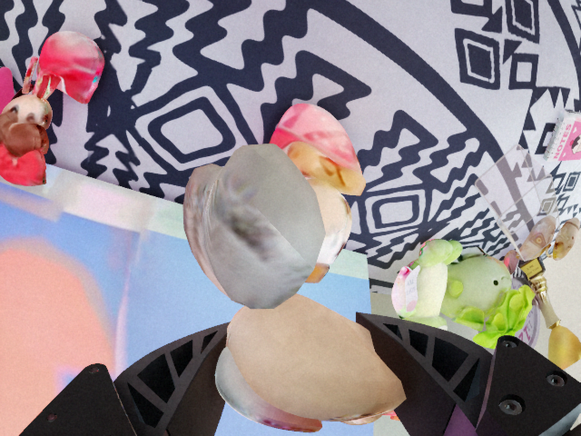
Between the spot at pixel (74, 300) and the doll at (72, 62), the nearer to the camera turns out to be the doll at (72, 62).
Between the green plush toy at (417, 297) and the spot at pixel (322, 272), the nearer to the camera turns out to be the spot at pixel (322, 272).
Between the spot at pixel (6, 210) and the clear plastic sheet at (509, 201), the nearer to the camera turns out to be the spot at pixel (6, 210).
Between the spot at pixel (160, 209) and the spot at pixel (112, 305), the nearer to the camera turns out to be the spot at pixel (112, 305).
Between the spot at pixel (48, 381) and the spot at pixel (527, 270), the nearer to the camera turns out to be the spot at pixel (48, 381).
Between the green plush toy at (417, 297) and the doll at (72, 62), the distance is 0.469 m.
